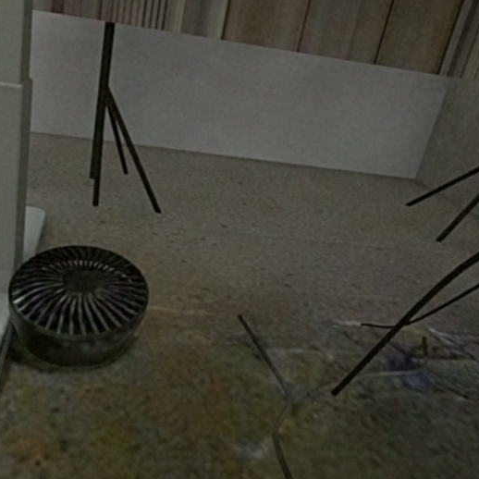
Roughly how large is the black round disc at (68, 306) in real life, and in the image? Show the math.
True size ≈ 19.3 cm
Edge pixels: (8, 306), (147, 306)
Size in the image = 147 − 8 = 139 px
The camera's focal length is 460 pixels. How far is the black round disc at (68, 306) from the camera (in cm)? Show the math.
Depth = focal length × true size ÷ size in the image = 460 × 19.3 ÷ 139 = 63.9 cm
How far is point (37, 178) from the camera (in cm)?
130.2
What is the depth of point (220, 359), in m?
0.71
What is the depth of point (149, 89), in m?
1.73
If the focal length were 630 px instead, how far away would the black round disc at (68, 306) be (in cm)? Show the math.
Depth = focal length × true size ÷ size in the image = 630 × 19.3 ÷ 139 = 87.5 cm
